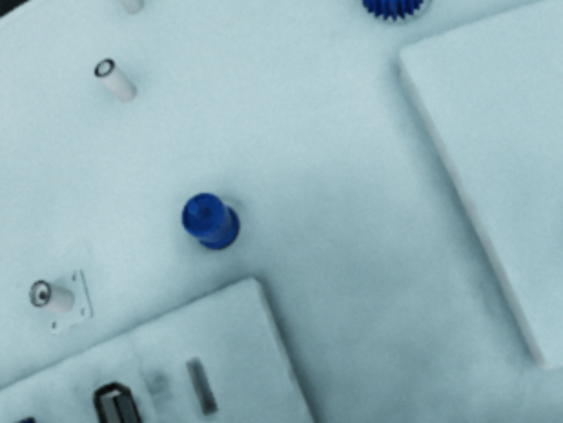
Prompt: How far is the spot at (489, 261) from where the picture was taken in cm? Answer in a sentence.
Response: Relative to the camera, the spot at (489, 261) sits at a depth of 16.6 cm.

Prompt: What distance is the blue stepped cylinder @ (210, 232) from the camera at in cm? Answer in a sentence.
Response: The distance from the camera to the blue stepped cylinder @ (210, 232) is 17.2 cm.

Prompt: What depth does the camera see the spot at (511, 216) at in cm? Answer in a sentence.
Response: The picture puts the spot at (511, 216) at a depth of 15.5 cm.

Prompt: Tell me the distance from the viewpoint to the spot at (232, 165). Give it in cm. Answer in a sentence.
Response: From where the picture was taken, the spot at (232, 165) is about 19.4 cm away.

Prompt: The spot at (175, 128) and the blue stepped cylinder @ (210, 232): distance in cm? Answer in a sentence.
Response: The vector from the spot at (175, 128) to the blue stepped cylinder @ (210, 232) has a length of 4.9 cm.

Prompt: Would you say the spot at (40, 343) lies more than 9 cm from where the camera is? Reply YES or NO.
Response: YES

